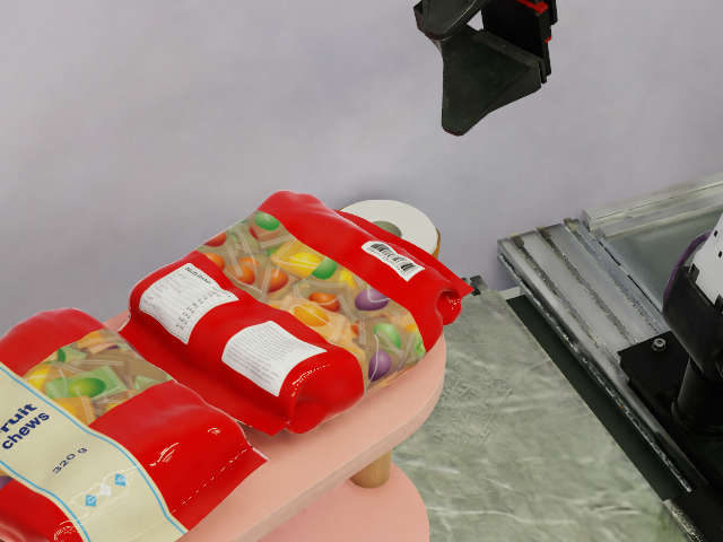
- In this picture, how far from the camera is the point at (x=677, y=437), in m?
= 1.57
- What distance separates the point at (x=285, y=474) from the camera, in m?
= 1.03
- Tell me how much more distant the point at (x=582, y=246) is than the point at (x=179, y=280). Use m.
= 0.72
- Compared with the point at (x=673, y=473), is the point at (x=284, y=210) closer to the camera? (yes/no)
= yes
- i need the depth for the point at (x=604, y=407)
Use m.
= 1.66
